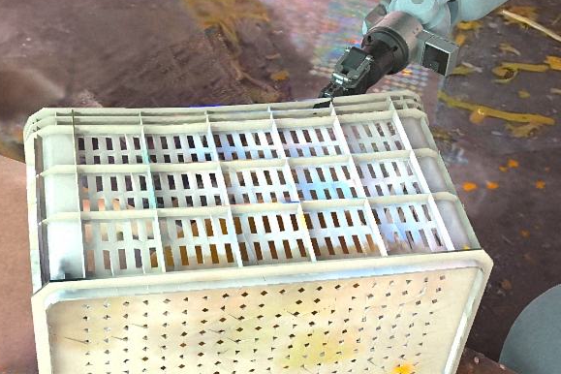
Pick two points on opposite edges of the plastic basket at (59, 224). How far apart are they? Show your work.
True size ≈ 50.3 cm
Opposite edges: (30, 250), (472, 229)
Apparent size = √((472 − 30)² + (250 − 229)²) = 442 px
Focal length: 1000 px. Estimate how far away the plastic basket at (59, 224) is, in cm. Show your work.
Depth = focal length × true size ÷ apparent size = 1000 × 50.3 ÷ 442 = 113.8 cm
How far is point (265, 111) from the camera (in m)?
1.26
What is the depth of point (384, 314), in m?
1.17
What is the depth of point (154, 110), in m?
1.25
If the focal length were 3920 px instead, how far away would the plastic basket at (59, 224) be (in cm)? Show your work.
Depth = focal length × true size ÷ apparent size = 3920 × 50.3 ÷ 442 = 446.1 cm
